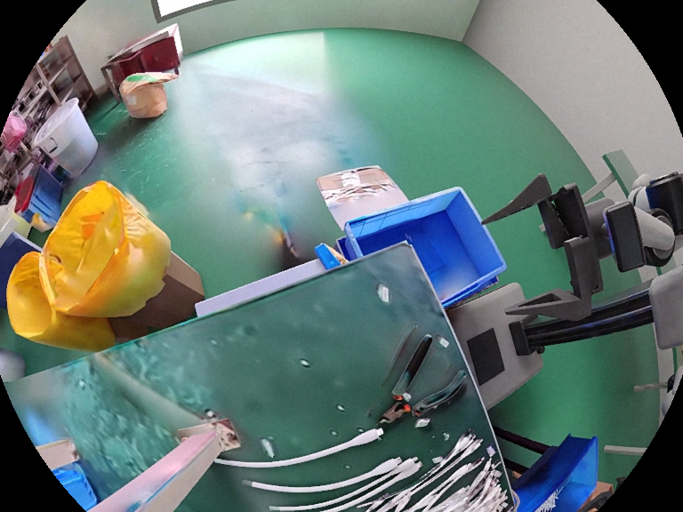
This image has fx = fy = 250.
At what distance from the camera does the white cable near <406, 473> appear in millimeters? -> 213 mm.
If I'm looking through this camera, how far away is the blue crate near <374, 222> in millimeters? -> 674 mm.
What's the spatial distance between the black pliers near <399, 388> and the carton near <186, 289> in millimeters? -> 859 mm.
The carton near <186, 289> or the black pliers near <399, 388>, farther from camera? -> The carton.
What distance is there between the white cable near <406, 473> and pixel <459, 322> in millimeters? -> 755 mm.
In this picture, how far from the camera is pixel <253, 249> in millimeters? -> 1077 mm.
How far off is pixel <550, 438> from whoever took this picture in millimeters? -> 844 mm.
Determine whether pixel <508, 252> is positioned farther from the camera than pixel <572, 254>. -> Yes.
